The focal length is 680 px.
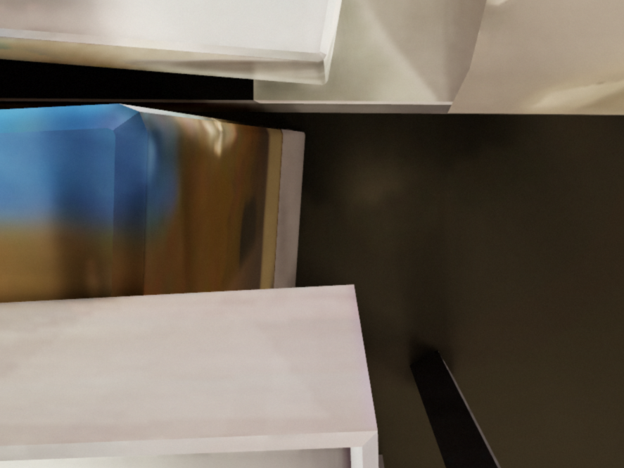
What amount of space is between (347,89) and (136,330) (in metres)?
0.164

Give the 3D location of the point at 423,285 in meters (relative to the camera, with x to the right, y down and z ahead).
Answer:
(0.153, 0.071, 0.946)

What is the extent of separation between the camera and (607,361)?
3.130 feet

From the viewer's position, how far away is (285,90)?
0.248 m

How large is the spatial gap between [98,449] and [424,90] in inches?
8.07

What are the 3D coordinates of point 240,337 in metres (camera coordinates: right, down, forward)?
(-0.010, 0.014, 0.096)

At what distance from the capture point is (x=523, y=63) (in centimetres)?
20.7

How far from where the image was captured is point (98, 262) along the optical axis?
12.6cm

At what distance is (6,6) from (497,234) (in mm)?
834

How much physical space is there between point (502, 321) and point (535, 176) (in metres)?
0.203

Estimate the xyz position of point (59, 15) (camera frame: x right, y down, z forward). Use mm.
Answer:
(-62, -54, 168)

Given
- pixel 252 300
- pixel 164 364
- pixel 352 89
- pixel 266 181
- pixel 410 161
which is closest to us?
pixel 164 364

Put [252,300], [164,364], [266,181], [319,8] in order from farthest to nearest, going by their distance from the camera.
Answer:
[266,181] → [319,8] → [252,300] → [164,364]

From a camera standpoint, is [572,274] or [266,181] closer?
[266,181]

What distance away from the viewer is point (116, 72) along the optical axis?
248mm

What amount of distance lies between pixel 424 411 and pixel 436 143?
37.6 centimetres

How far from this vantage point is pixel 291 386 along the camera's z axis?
0.076m

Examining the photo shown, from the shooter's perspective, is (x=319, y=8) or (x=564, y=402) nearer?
(x=319, y=8)

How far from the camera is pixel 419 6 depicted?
242 mm

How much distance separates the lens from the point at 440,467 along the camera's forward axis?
3.224 feet

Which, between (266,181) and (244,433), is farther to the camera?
(266,181)

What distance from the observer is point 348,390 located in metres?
0.073

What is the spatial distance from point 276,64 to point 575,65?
91 mm
